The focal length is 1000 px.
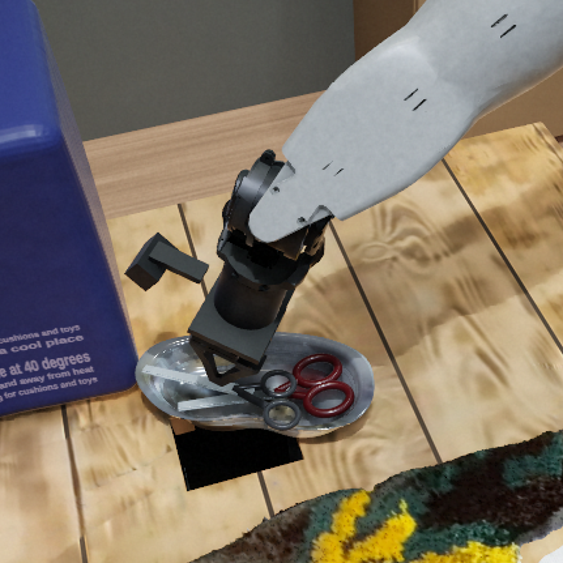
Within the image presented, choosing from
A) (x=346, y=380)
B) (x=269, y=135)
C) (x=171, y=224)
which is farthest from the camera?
(x=269, y=135)

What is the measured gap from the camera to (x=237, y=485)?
91.7cm

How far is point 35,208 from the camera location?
32.53 inches

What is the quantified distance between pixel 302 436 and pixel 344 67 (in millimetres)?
1870

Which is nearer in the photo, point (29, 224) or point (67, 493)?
point (29, 224)

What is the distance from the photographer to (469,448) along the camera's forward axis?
0.924m

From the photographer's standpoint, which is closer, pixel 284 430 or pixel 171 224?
pixel 284 430

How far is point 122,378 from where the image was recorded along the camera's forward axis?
38.71 inches

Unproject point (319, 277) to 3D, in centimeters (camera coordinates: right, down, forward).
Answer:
(4.2, -0.4, 111.2)

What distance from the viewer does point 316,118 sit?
70.2 cm

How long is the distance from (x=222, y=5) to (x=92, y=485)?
5.758 ft

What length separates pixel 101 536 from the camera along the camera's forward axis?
890 millimetres

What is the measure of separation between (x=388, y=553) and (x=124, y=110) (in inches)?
75.61

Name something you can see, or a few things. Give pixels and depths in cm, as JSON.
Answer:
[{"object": "rooster rug", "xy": [448, 545], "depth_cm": 84.9}, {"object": "black-handled scissors", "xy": [248, 388], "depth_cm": 95.3}, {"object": "red-handled scissors", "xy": [312, 384], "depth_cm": 96.0}]

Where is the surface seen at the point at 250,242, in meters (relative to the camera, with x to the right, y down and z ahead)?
(-0.024, -0.030, 0.761)

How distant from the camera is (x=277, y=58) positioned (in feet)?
8.513

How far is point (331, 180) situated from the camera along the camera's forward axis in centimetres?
71.2

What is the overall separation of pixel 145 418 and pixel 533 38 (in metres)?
0.533
